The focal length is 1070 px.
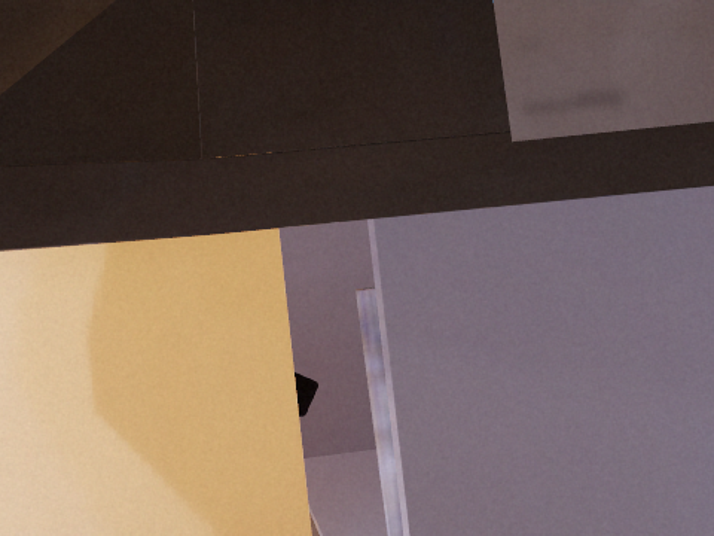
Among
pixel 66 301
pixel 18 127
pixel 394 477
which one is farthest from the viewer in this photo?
pixel 394 477

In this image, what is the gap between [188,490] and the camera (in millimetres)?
418

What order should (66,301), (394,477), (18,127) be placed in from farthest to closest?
(394,477) > (66,301) > (18,127)

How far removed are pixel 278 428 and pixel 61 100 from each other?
149 mm

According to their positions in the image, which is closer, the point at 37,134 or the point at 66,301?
the point at 37,134

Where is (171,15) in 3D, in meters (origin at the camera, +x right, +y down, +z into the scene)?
(-0.072, -0.097, 0.412)

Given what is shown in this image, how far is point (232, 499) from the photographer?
1.376 feet

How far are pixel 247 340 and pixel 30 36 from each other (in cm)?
14.0

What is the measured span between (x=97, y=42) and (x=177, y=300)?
10.2 centimetres

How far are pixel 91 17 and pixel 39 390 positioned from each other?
0.144 m

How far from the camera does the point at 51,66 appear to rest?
1.275 feet

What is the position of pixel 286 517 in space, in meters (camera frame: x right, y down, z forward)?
(-0.028, 0.098, 0.421)

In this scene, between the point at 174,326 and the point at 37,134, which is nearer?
the point at 37,134

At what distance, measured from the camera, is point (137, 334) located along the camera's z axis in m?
0.417

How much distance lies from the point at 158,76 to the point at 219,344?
0.348ft

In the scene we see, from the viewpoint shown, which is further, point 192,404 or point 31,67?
point 192,404

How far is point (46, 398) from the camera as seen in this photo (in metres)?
0.415

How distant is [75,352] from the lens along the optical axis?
41.6 cm

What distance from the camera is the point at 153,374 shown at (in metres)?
0.418

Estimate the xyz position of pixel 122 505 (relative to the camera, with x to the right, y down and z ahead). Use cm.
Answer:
(-9.1, 9.3, 41.7)

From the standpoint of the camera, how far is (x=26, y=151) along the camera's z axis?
0.383 metres

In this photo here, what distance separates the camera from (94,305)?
41.7 cm

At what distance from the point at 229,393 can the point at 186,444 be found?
26 millimetres
